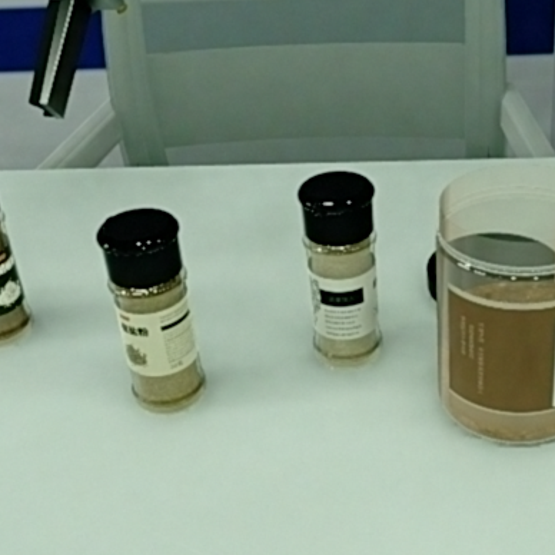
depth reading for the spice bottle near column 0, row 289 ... 59.1 centimetres.
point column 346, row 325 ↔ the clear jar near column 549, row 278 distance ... 13.7 centimetres.
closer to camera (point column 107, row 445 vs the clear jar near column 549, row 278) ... The clear jar near column 549, row 278.
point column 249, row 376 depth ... 55.9 centimetres.
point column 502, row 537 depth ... 43.7 centimetres.
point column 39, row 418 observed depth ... 54.8 centimetres.
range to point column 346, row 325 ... 53.5 centimetres.
